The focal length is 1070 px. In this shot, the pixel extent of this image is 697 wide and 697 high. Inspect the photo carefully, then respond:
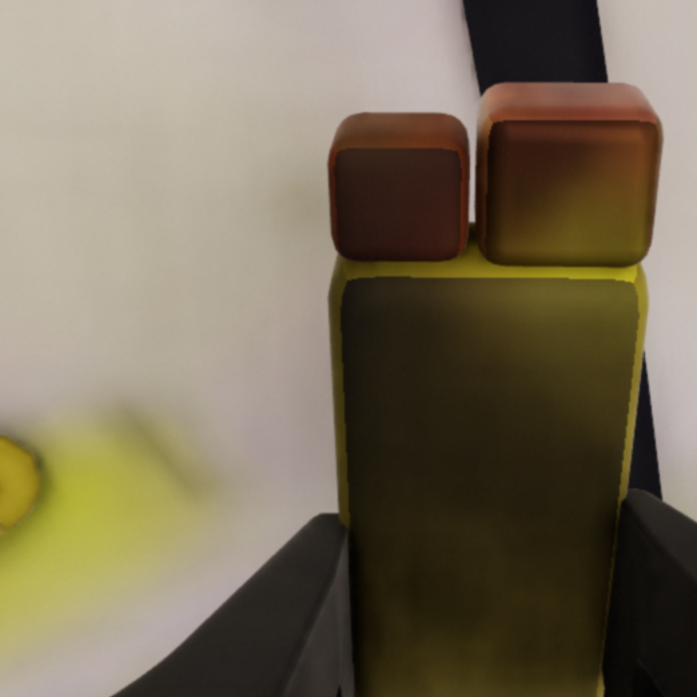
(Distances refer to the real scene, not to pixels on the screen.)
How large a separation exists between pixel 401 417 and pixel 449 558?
0.52 inches

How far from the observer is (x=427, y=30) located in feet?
0.48

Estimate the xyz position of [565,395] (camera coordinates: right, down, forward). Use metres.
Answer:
(0.015, 0.003, 0.075)

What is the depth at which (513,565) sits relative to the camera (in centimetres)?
8.2

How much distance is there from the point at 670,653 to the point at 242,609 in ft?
0.09

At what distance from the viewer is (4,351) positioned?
164 mm

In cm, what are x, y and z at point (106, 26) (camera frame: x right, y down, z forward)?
(-3.2, -4.3, 14.8)

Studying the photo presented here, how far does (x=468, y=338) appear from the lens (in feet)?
0.24

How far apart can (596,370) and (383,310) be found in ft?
0.05

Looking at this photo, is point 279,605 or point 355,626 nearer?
point 279,605

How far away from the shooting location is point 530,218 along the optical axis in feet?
0.23

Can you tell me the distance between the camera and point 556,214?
0.07 metres

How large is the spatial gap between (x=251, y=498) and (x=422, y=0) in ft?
0.26

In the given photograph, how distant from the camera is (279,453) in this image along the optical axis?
6.61 inches

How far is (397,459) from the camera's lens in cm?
7.8

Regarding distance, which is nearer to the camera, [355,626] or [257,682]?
[257,682]
